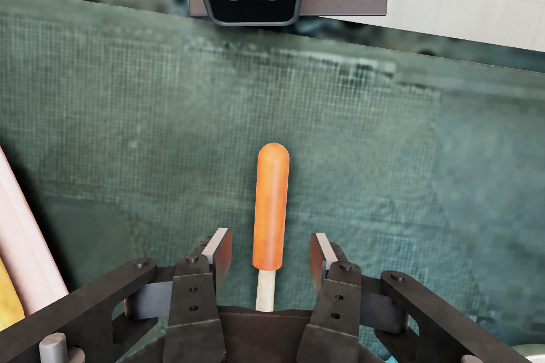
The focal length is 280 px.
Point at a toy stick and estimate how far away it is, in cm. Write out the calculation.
Location: (273, 179)
Edge pixels: (254, 226), (284, 228)
Apparent size = sqrt((284 - 254)^2 + (228 - 226)^2) = 30 px
True size: about 1.8 cm
Depth = focal length * true size / apparent size = 280 * 1.8 / 30 = 16.8 cm
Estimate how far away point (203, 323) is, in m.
0.064
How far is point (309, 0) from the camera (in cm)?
15.4
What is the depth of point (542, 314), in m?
0.193
